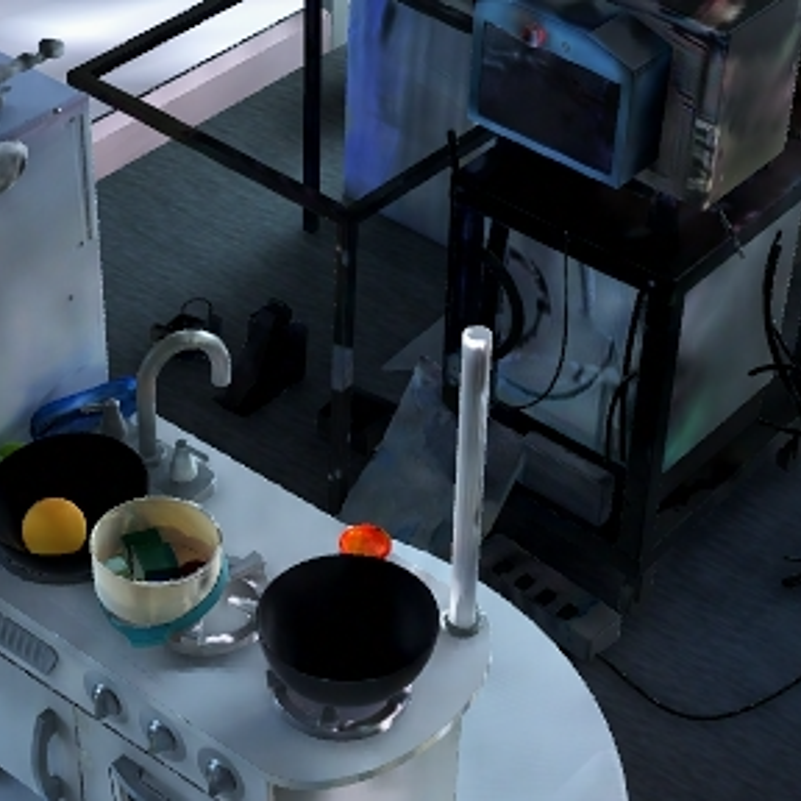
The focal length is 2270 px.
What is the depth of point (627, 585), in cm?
388.9
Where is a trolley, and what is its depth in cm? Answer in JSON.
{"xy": [649, 223], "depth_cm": 354.2}
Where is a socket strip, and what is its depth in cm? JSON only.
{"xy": [499, 554], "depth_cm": 395.7}
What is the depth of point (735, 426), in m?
4.053
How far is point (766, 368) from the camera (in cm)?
388.9
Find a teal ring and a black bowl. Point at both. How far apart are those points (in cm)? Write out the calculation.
Teal ring: at (157, 635), depth ≈ 213.8 cm
Black bowl: at (379, 638), depth ≈ 215.4 cm
Offset in the image plane ≈ 20.9 cm
Depth offset = 215.4 - 213.8 = 1.6 cm
Total distance = sqrt(offset in the image plane^2 + depth offset^2) = sqrt(20.9^2 + 1.6^2) = 21.0 cm
